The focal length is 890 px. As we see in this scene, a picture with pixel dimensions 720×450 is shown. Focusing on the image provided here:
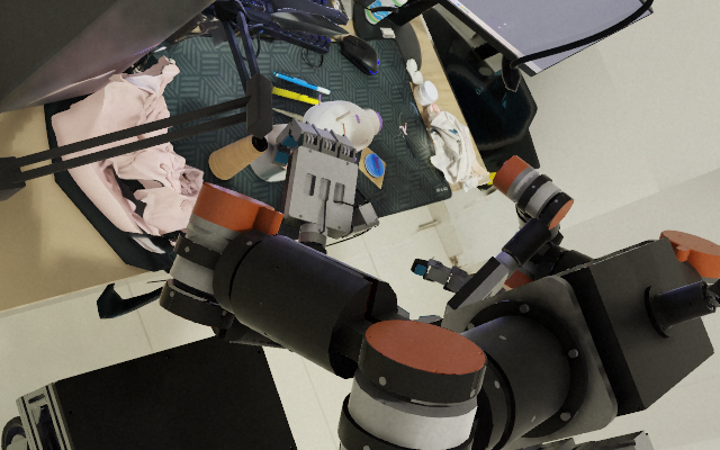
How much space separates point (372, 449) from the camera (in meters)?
0.820

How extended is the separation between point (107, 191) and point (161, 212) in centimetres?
10.1

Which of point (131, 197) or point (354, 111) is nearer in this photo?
point (131, 197)

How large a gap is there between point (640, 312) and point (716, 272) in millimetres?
480

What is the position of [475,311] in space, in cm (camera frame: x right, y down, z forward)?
(14.5, 10.8, 111.5)

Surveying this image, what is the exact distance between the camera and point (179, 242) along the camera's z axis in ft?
3.283

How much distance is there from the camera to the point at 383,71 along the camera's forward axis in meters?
2.042

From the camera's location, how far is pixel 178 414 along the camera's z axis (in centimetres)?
172.9

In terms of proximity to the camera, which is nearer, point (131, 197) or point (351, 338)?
point (351, 338)

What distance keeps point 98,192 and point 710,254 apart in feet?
3.316

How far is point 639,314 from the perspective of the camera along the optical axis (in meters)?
1.125

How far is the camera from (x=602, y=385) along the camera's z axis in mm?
1026

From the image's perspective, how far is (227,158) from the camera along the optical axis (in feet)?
4.858

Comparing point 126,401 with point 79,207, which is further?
point 126,401

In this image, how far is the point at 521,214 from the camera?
1611 millimetres

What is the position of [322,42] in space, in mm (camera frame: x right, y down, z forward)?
(-70, -337, 1640)

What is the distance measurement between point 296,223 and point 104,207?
282mm
